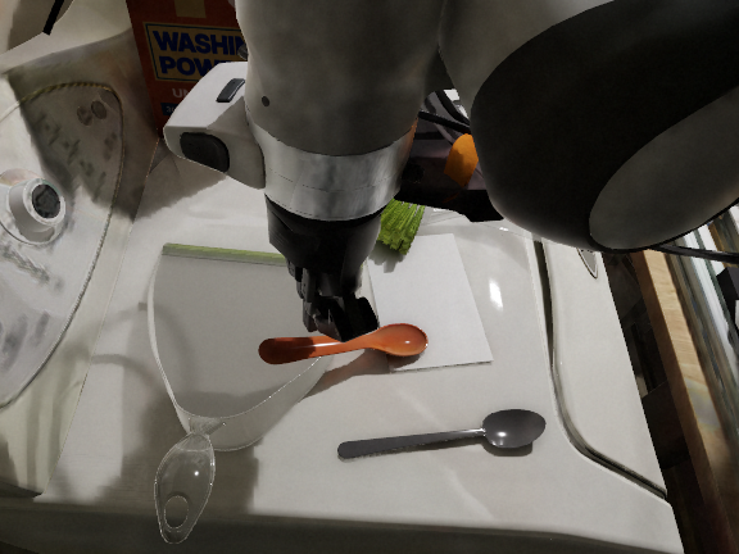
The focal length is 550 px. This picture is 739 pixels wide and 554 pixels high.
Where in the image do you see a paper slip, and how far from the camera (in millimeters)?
[431, 307], 550 millimeters

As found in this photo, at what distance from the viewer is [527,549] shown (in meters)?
0.51

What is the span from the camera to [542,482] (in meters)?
0.47

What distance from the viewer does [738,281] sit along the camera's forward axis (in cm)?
69.8

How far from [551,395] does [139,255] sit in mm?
425

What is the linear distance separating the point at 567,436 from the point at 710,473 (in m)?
0.22

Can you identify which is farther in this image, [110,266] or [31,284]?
[110,266]

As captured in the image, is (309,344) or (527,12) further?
(309,344)

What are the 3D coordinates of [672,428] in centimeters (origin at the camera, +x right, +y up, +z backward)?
(45.4, -22.9, -87.5)

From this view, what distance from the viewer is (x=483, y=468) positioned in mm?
471

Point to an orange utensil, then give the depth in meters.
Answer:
(393, 344), 0.516 meters

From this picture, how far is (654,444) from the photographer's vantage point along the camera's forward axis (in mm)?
915

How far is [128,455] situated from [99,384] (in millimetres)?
74

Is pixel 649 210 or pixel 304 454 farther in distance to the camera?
pixel 304 454

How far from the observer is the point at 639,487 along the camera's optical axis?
0.54 meters

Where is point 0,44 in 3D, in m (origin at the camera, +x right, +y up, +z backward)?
(-0.624, 0.394, -0.879)

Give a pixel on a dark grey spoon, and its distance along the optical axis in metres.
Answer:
(517, 430), 0.488 metres

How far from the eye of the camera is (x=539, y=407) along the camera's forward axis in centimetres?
51.0

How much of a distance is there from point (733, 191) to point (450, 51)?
4.40 inches

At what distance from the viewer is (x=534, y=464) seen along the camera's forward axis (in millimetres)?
478
